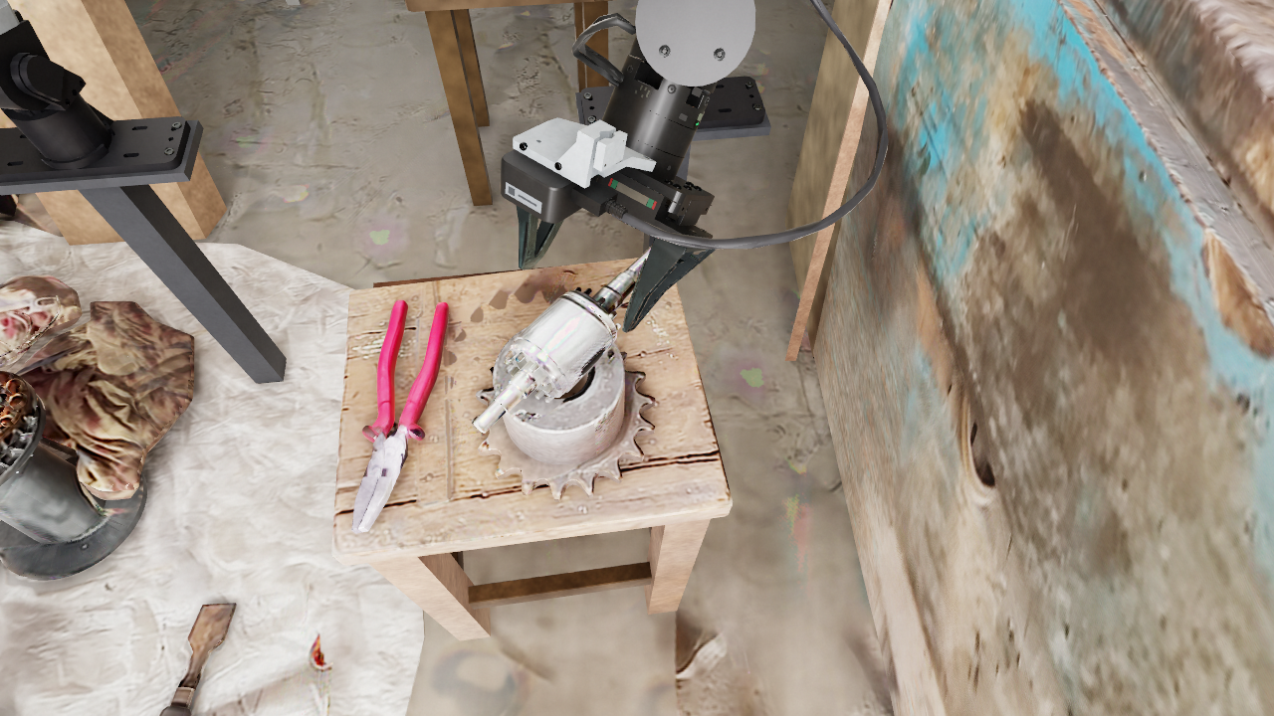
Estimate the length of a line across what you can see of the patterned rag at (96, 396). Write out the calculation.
Physical size ≈ 25.0 cm
Endpoints: (62, 452), (148, 314)
Size in the image = √((148 − 62)² + (452 − 314)²) = 163 px
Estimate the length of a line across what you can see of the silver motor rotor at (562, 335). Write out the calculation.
Physical size ≈ 5.2 cm
Endpoints: (541, 314), (593, 365)
Size in the image = √((593 − 541)² + (365 − 314)²) = 73 px
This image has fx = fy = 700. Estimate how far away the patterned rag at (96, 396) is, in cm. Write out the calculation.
Distance from the camera = focal length × physical size ÷ size in the image = 700 × 25.0 ÷ 163 = 107.4 cm
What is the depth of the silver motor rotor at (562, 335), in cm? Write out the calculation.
Distance from the camera = focal length × physical size ÷ size in the image = 700 × 5.2 ÷ 73 = 49.9 cm
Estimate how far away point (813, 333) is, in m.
1.150
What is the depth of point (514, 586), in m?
0.800
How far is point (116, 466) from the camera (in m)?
0.932
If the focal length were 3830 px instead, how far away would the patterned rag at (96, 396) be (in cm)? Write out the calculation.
Distance from the camera = focal length × physical size ÷ size in the image = 3830 × 25.0 ÷ 163 = 587.4 cm
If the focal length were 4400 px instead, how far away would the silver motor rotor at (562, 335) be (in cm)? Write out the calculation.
Distance from the camera = focal length × physical size ÷ size in the image = 4400 × 5.2 ÷ 73 = 313.4 cm
